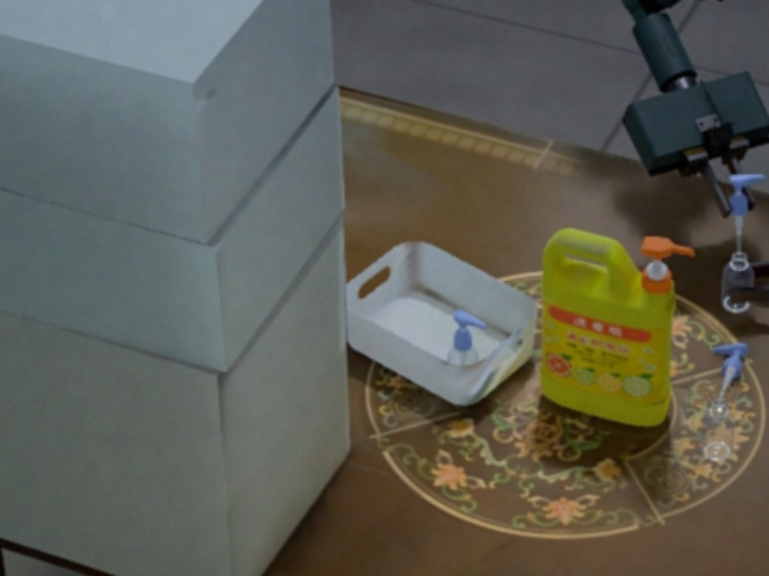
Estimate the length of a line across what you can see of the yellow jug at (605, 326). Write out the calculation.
True span ≈ 14.6 cm
Edges: (542, 324), (672, 330)
Span in pixels = √((672 - 542)² + (330 - 324)²) = 130 px
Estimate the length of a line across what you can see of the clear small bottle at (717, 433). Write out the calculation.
True span ≈ 7.2 cm
Edges: (716, 461), (720, 398)
Span in pixels = √((720 - 716)² + (461 - 398)²) = 63 px
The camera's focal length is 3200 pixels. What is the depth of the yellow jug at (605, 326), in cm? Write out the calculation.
Depth = focal length × true span / span in pixels = 3200 × 14.6 / 130 = 359.4 cm
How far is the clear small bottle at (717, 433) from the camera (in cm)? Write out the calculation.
Depth = focal length × true span / span in pixels = 3200 × 7.2 / 63 = 365.7 cm
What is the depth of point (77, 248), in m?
3.092
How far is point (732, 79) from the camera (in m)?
3.644
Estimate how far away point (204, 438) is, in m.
3.182
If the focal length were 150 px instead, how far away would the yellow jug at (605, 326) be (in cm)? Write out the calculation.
Depth = focal length × true span / span in pixels = 150 × 14.6 / 130 = 16.8 cm
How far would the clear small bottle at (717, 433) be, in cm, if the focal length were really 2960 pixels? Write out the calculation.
Depth = focal length × true span / span in pixels = 2960 × 7.2 / 63 = 338.3 cm
